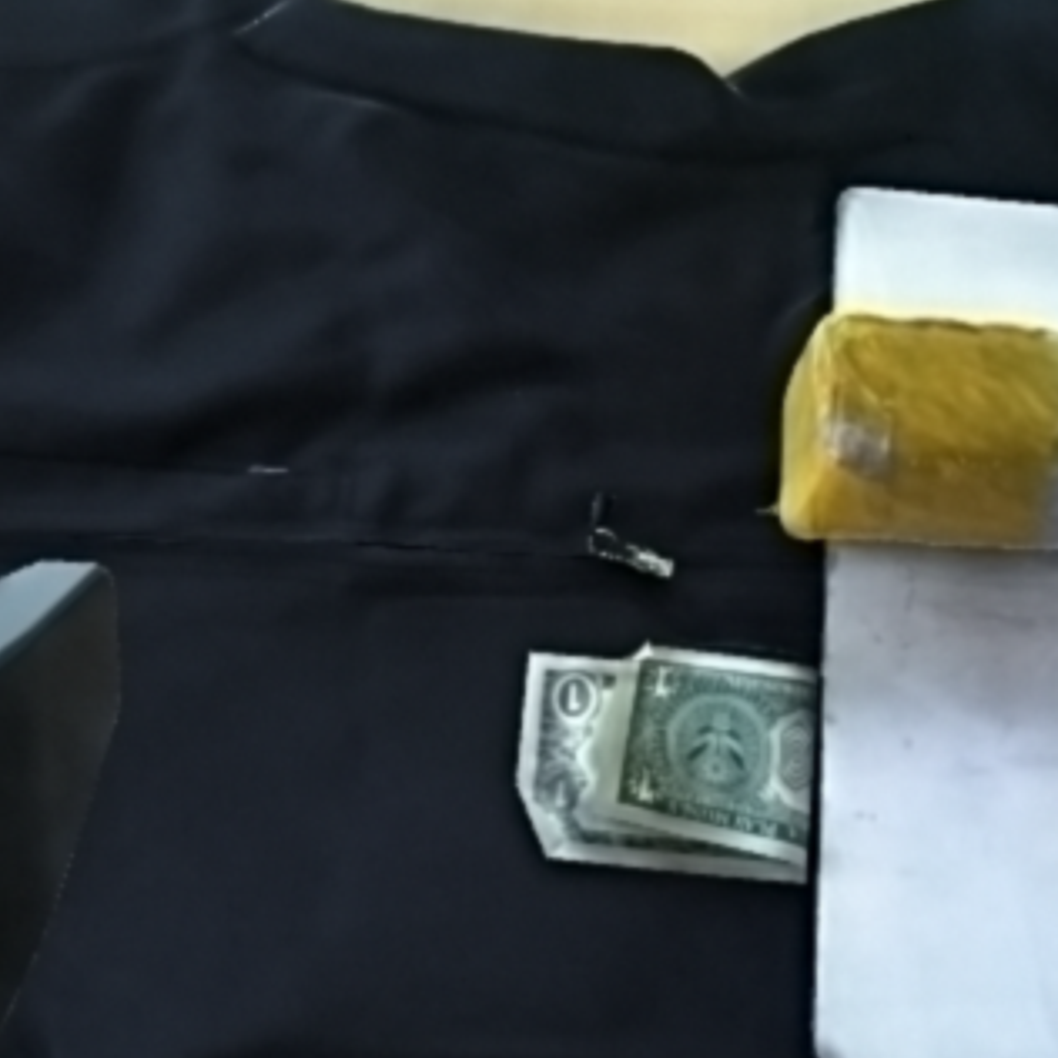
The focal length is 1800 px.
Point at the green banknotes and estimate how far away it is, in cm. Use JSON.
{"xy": [651, 754], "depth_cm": 53.1}
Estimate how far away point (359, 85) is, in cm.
65.2
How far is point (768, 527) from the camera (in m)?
0.593
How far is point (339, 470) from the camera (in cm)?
59.3
